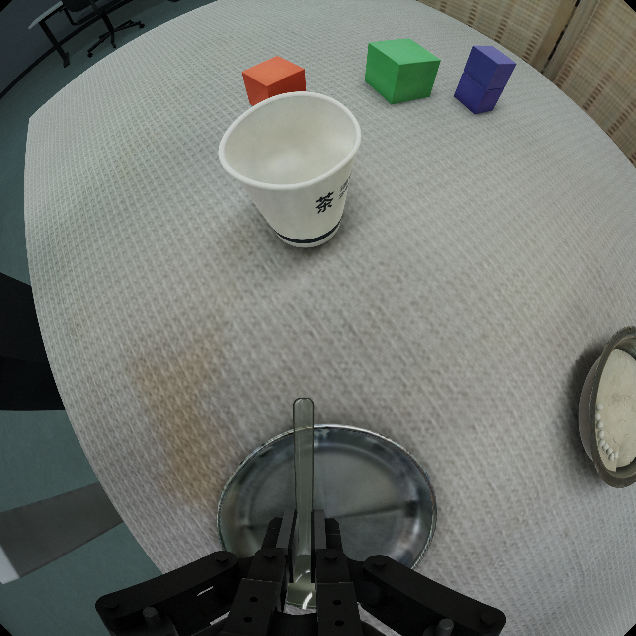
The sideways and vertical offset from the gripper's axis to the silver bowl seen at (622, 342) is 263 millimetres right and 90 millimetres up.
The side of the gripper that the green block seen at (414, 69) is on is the right.
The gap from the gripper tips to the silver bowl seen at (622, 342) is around 279 millimetres.
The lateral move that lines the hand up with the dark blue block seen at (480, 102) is 174 millimetres right.
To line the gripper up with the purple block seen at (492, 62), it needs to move 171 millimetres right.
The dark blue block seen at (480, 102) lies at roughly 226 millimetres from the camera.
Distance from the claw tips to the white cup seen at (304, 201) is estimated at 171 millimetres.
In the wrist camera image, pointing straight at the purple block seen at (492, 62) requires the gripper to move up.
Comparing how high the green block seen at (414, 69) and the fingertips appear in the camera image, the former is higher.
